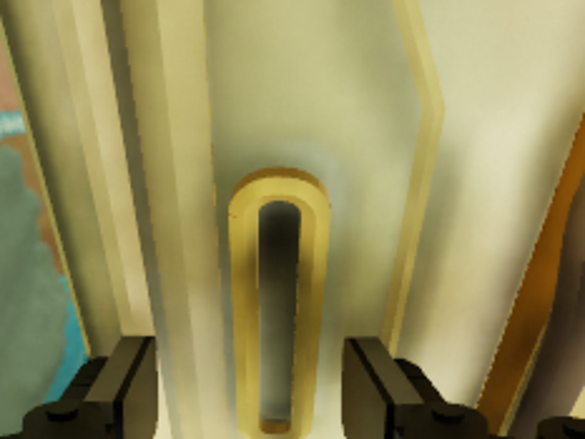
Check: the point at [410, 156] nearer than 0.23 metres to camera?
Yes
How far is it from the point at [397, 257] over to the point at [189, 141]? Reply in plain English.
Roughly 0.05 metres in a straight line.
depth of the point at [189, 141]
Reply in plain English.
Close to 0.12 metres.
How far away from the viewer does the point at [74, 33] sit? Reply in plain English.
Roughly 0.11 metres.
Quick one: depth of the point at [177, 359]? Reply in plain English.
Estimated at 0.16 metres.
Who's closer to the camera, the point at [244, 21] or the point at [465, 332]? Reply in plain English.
Closer: the point at [244, 21]
